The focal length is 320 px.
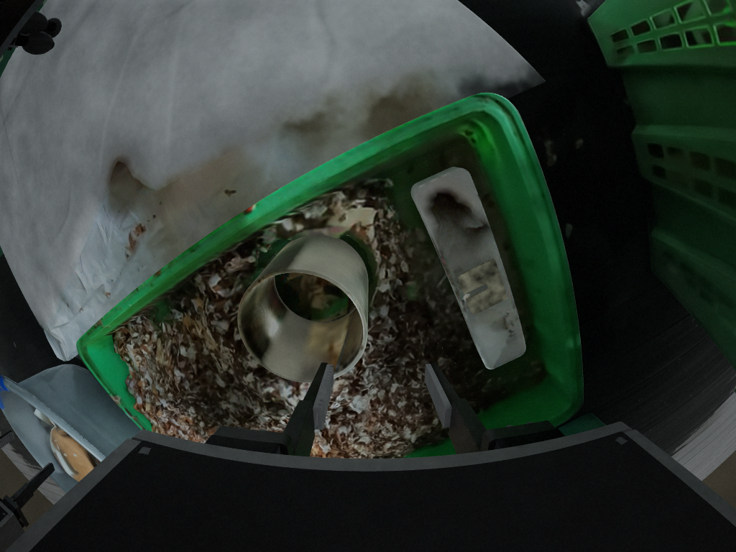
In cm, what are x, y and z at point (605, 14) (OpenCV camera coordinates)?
(22.3, -24.6, 16.5)

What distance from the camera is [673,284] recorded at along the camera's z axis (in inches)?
9.95

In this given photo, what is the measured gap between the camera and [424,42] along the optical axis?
0.221m

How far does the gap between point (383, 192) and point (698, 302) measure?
1.164 ft

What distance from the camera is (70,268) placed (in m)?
0.296

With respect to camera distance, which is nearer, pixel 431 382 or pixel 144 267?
pixel 431 382

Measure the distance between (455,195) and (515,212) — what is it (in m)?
0.060

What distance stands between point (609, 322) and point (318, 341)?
14.15 inches

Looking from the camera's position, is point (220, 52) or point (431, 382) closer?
point (431, 382)

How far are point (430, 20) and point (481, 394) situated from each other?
0.406 m

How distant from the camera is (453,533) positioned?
48 mm

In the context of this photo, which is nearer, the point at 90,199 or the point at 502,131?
the point at 502,131

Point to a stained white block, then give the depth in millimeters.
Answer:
(469, 233), 261 millimeters

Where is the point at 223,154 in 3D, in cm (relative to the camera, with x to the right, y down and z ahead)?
(-12.9, -10.9, 25.2)

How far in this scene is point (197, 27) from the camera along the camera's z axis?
208mm

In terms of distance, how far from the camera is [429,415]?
329 mm

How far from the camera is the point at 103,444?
274 millimetres

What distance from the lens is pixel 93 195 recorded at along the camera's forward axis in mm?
264
